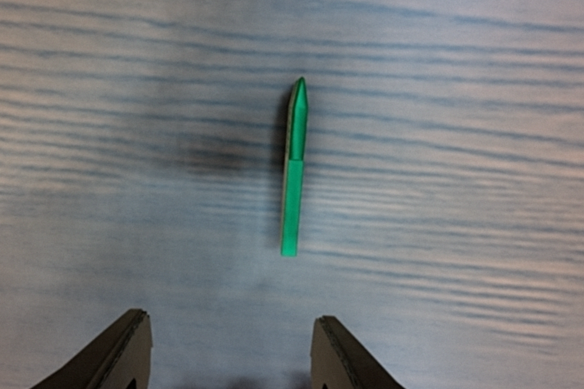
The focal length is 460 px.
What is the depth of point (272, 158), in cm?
14.2
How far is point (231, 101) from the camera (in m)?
0.140
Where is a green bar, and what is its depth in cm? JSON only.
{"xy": [290, 212], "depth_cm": 12.4}
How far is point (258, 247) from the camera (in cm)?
14.9
